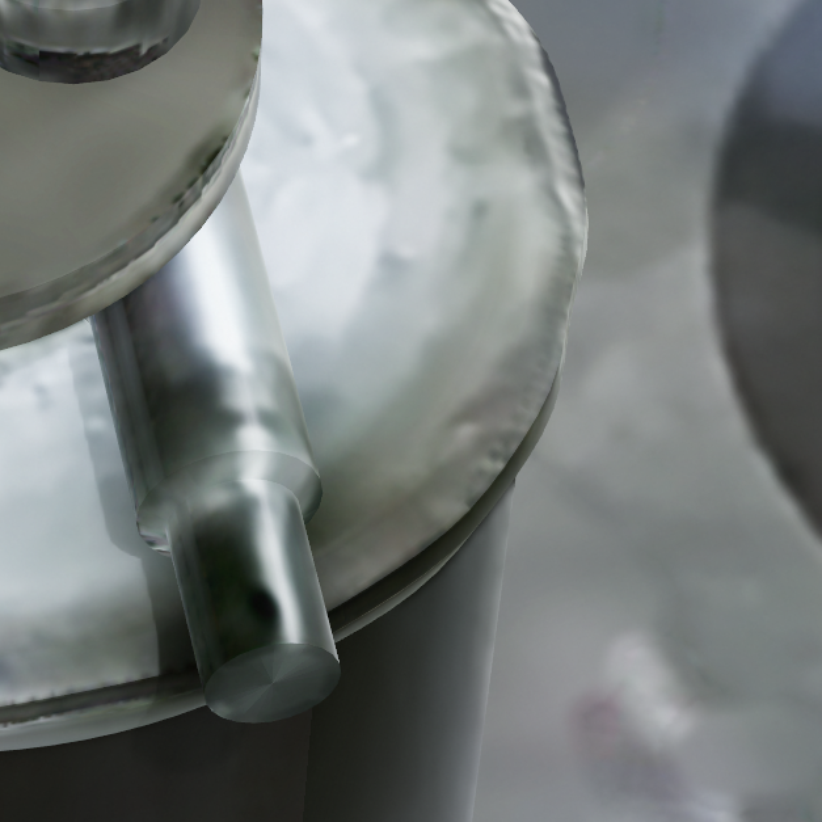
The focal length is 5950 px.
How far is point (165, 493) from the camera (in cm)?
74.4
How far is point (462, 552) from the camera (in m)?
0.797
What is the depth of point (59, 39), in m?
0.754
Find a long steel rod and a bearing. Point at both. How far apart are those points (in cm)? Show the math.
Long steel rod: pixel (224, 374), depth ≈ 74.9 cm
Bearing: pixel (106, 16), depth ≈ 75.1 cm
Difference across the image ≈ 4.7 cm
Depth difference = 75.1 - 74.9 = 0.2 cm
Total distance = √(difference across the image² + depth difference²) = √(4.7² + 0.2²) = 4.7 cm
